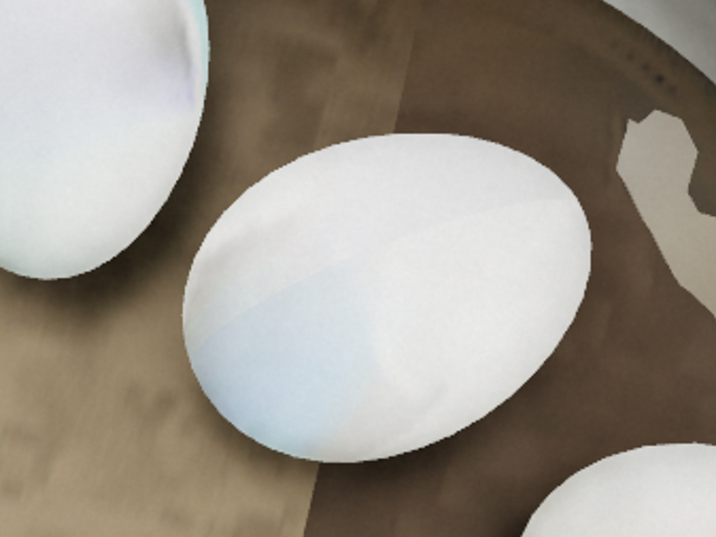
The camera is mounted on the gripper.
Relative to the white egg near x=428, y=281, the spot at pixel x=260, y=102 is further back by 43 mm.
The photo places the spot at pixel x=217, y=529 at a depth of 152 mm.
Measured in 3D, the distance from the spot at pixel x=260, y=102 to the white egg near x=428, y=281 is 58 mm.
